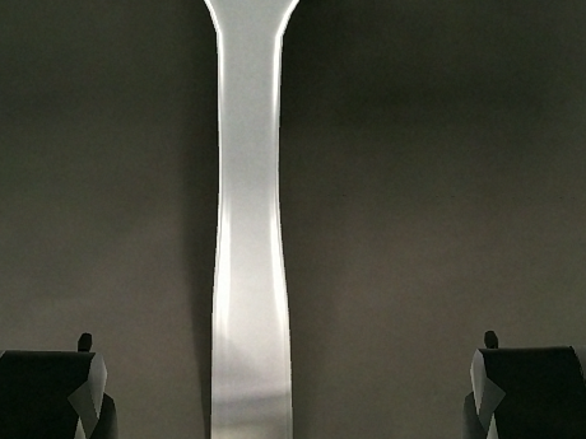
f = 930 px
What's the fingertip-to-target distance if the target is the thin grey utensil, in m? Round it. 0.07 metres
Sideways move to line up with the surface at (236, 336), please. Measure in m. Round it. left 0.01 metres
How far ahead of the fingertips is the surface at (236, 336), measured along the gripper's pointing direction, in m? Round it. 0.04 metres
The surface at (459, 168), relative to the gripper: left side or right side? right
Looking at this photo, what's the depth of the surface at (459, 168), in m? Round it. 0.14 metres
